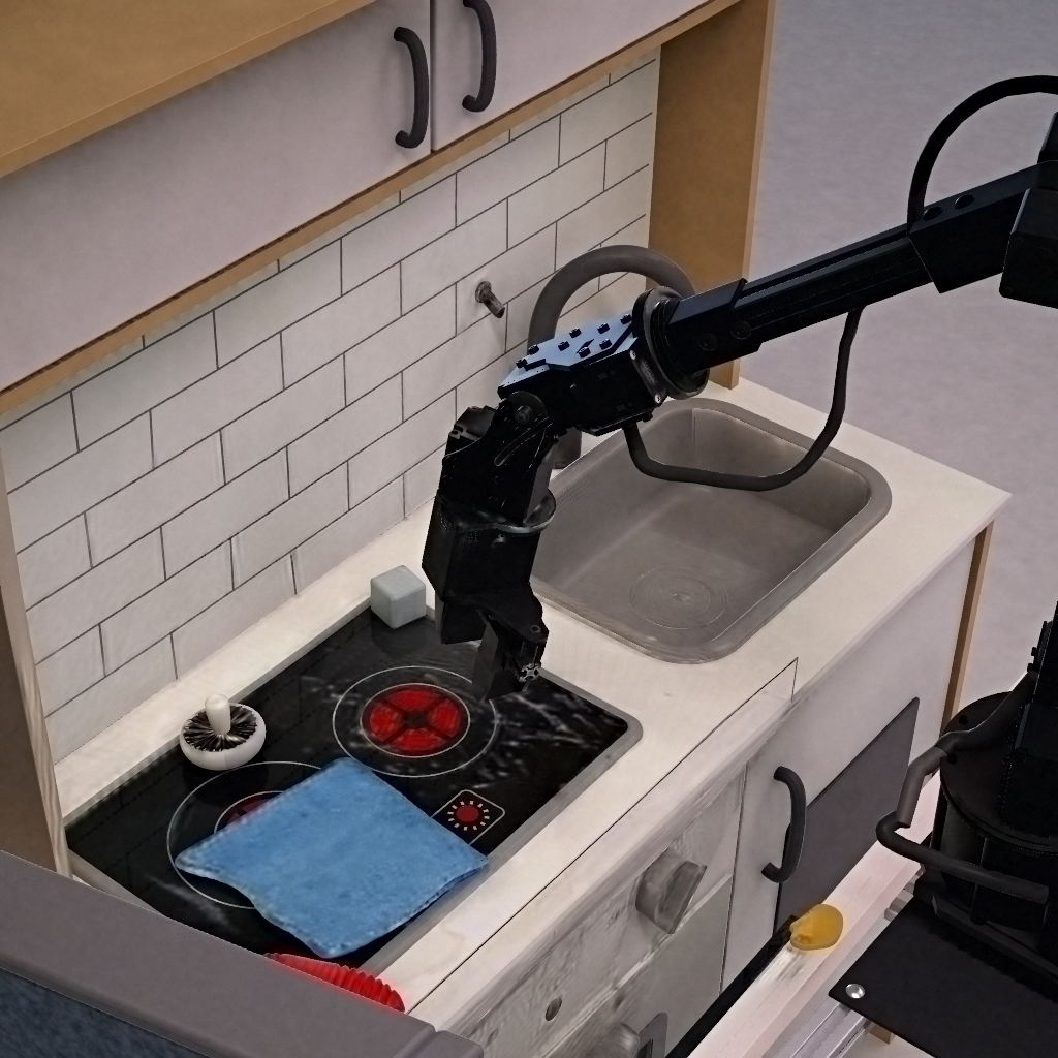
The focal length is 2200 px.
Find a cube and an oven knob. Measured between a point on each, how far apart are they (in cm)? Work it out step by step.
Cube: at (389, 591), depth ≈ 127.6 cm
Oven knob: at (668, 907), depth ≈ 121.0 cm
Difference across the image ≈ 23.3 cm
Depth difference = 127.6 − 121.0 = 6.6 cm
Total distance = √(difference across the image² + depth difference²) = √(23.3² + 6.6²) = 24.2 cm
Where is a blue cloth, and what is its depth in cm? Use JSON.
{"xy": [347, 837], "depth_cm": 114.3}
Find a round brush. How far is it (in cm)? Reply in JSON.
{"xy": [214, 734], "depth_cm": 118.7}
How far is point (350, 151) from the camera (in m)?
1.087
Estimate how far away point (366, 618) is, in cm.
129.5
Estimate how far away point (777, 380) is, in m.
2.476
